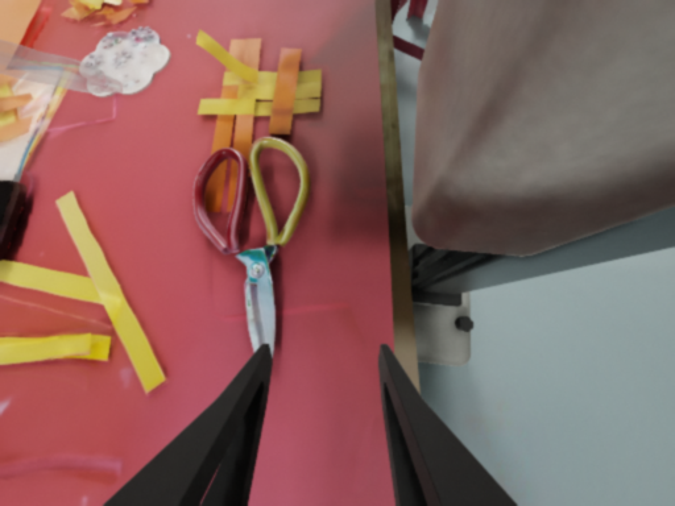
Input: Can you tell if the pale card near (11, 154) is closer to the camera than the scissors near (257, 286)? Answer in JSON.
Output: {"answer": false}
Input: Can you tell if the orange paper strip near (282, 102) is closer to the camera than the point at (223, 500)? Answer in JSON.
Output: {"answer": false}
Input: Can you tell if the point at (227, 459) is closer to the camera than the long yellow paper strip near (83, 244)? Answer in JSON.
Output: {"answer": true}
Input: Can you tell if the point at (131, 42) is closer to the camera than the point at (205, 168)? Answer in JSON.
Output: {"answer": false}
Input: Can you tell if the point at (454, 79) is closer to the camera than the point at (593, 257)? Answer in JSON.
Output: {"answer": true}
Input: Find the depth of the point at (460, 211). In millimeters, please. Answer in JSON.
Output: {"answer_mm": 121}
